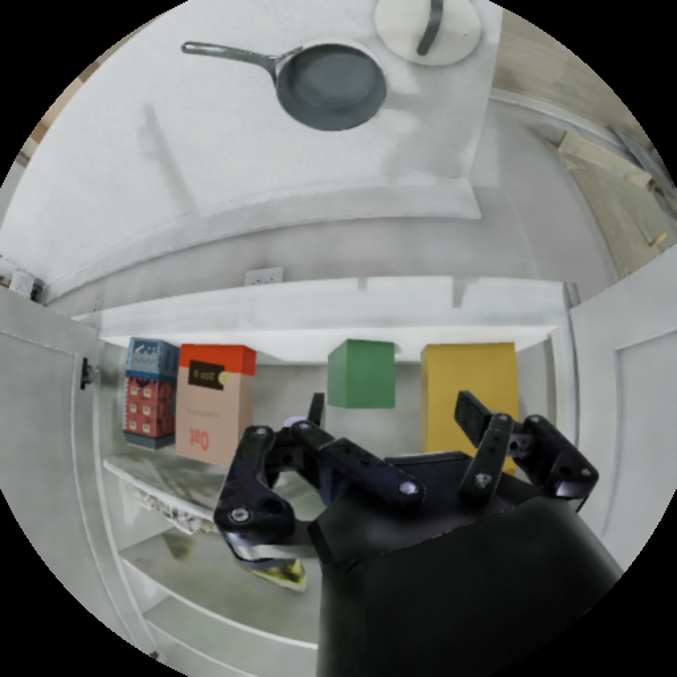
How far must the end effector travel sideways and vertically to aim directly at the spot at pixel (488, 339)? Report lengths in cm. right: 15.0; up: 1.3
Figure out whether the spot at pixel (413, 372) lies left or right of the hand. right
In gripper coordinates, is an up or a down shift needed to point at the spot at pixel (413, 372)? down
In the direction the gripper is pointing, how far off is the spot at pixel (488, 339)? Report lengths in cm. 12.2
